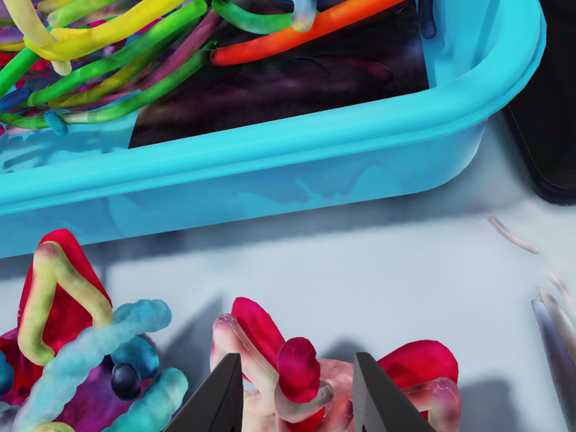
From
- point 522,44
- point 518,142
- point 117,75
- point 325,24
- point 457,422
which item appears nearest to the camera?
point 457,422

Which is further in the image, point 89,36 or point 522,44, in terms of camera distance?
point 89,36

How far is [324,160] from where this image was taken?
0.161 meters

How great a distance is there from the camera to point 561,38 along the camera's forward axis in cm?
20.6

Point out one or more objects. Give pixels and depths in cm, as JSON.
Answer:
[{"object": "pale yellow pipe cleaner", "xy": [31, 23], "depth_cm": 15.2}]

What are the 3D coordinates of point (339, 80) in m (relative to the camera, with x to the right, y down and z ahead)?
(0.023, -0.060, 0.200)

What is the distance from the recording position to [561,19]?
0.211 meters

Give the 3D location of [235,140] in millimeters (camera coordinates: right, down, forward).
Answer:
(-17, -24, 145)

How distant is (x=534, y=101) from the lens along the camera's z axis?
194 mm

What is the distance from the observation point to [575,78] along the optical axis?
0.638 ft

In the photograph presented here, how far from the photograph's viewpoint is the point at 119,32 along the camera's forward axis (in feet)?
0.538

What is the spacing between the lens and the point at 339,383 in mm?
138

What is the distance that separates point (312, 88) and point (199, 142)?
0.241 feet

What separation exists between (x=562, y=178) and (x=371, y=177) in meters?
0.074

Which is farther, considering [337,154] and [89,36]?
[89,36]

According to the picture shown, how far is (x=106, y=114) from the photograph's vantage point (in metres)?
0.213

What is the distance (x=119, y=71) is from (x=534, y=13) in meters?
0.169

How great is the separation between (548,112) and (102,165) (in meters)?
0.177
